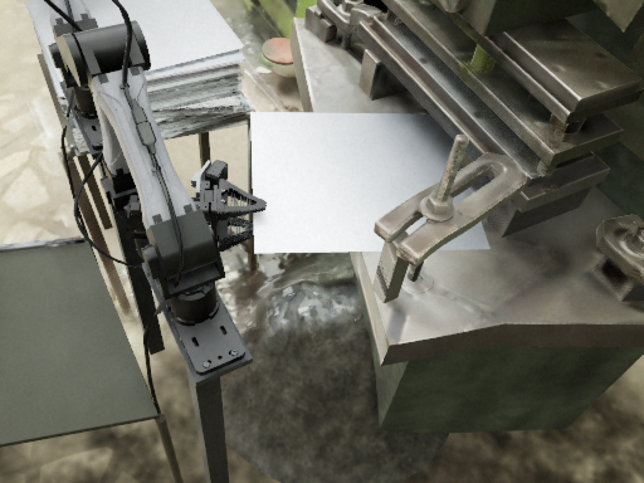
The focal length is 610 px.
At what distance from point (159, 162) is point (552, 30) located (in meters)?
0.56

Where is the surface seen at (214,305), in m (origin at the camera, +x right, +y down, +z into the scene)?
(-0.145, 0.086, 0.822)

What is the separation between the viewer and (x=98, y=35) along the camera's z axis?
29.18 inches

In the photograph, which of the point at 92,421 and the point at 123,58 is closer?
the point at 123,58

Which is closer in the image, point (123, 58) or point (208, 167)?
point (123, 58)

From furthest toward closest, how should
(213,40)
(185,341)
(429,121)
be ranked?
(213,40) → (429,121) → (185,341)

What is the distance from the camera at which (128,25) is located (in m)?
0.71

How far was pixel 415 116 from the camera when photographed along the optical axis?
1.15m

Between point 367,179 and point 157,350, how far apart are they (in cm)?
97.1

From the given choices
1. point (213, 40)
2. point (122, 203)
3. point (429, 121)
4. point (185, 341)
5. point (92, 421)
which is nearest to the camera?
point (185, 341)

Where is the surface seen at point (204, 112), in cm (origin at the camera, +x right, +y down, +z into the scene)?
(-26.3, -28.8, 136.2)

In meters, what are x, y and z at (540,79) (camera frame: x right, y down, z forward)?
(0.287, -0.212, 0.800)

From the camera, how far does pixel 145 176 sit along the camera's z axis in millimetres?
741

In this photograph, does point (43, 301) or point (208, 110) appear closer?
point (43, 301)

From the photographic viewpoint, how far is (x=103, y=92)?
29.03 inches

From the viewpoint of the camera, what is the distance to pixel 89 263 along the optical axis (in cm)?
123.1

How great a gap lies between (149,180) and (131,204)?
0.594 ft

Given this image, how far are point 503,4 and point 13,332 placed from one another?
991 millimetres

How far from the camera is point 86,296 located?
1.18 meters

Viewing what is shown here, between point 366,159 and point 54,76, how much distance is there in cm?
65.7

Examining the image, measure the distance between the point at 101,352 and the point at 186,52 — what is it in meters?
0.64

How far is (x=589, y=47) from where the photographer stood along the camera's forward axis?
2.712 ft

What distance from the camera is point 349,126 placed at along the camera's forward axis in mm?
1109
